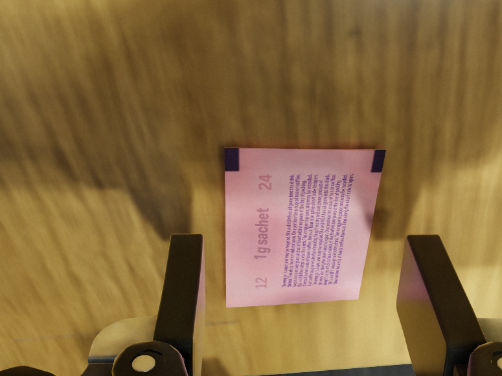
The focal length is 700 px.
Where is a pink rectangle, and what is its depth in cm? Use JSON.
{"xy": [285, 253], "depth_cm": 17.1}
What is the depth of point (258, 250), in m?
0.171
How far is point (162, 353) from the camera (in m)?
0.117
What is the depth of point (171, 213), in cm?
16.6
